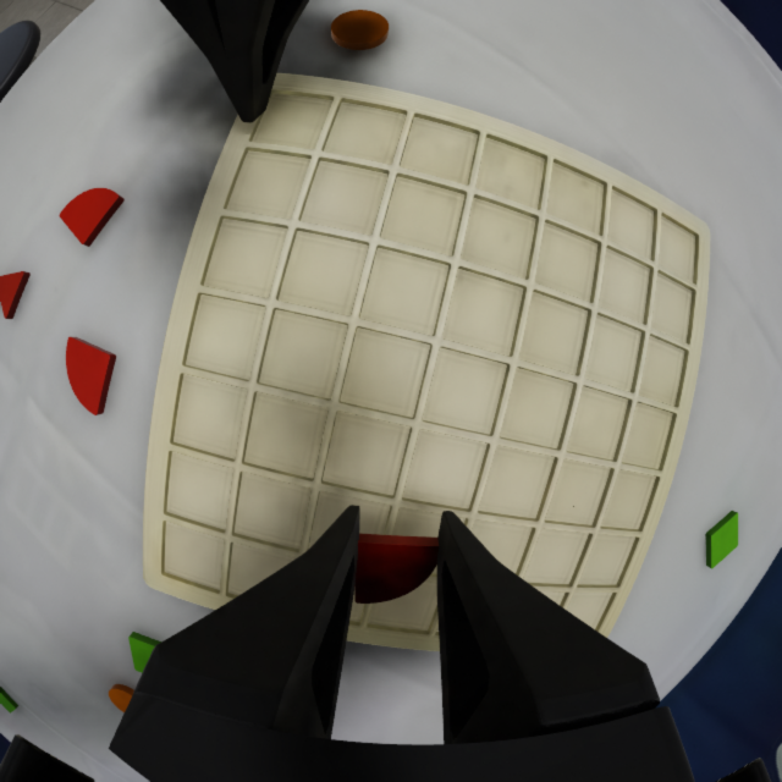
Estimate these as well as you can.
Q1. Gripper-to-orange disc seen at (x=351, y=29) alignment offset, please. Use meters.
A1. 0.023 m left and 0.177 m up

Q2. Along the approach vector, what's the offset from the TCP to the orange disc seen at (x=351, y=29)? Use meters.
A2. around 0.085 m

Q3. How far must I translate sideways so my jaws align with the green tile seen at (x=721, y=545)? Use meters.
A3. 0.182 m right

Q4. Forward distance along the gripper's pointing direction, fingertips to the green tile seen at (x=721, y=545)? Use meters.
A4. around 0.026 m

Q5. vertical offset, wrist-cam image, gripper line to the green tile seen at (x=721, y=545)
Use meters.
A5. 0.061 m down

